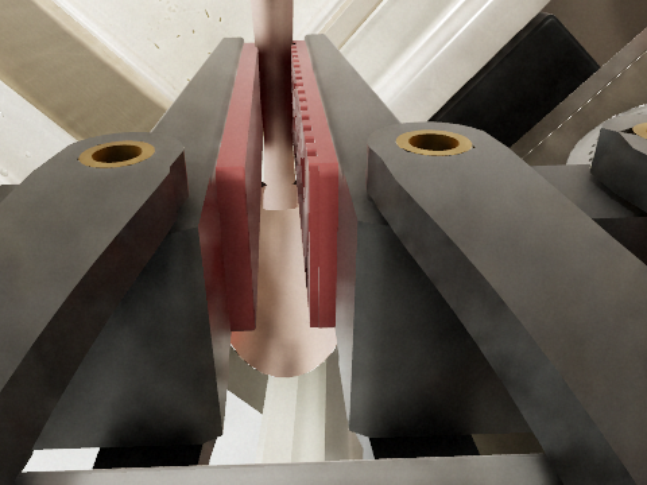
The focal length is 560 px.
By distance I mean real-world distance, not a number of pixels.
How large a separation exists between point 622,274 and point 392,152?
0.064 feet

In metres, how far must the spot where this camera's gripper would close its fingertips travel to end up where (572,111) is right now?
0.522

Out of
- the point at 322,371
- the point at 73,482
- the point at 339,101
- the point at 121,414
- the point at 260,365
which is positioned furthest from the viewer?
the point at 322,371

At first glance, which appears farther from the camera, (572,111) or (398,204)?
(572,111)

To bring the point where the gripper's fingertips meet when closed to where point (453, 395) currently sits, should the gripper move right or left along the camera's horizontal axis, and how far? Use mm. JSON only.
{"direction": "right", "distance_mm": 22}

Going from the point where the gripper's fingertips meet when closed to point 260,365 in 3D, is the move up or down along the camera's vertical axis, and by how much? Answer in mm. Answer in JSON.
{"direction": "down", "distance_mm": 65}

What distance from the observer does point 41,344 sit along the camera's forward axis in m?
0.025

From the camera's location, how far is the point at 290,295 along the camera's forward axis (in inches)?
5.91

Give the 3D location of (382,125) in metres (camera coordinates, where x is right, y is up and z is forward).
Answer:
(0.007, 0.013, 0.065)

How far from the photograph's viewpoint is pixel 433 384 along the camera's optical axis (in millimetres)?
52

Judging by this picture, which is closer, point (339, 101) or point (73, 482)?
point (73, 482)

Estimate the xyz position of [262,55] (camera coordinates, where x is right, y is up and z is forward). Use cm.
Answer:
(-1.2, 3.7, 11.0)

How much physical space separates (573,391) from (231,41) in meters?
0.105

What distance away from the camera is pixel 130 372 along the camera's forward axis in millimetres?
49

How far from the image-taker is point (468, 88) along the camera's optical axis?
1.017m

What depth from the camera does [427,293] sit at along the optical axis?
0.047 meters

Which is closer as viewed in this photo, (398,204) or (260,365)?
(398,204)

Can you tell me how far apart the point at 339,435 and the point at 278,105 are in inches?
17.54

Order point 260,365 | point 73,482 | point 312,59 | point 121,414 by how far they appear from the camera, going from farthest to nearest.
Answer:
1. point 260,365
2. point 312,59
3. point 121,414
4. point 73,482

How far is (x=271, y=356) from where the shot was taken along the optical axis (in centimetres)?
15.2

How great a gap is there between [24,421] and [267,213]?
0.111 m

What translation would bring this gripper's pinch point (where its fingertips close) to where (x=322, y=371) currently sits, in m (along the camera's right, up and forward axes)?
(0.009, -0.206, 0.637)

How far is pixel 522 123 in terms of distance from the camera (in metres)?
1.019

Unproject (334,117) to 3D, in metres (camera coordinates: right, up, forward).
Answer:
(0.001, 0.015, 0.067)

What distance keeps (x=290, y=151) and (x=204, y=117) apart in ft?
0.174

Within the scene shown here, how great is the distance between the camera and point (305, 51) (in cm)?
10.5

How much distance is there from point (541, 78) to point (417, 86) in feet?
2.247
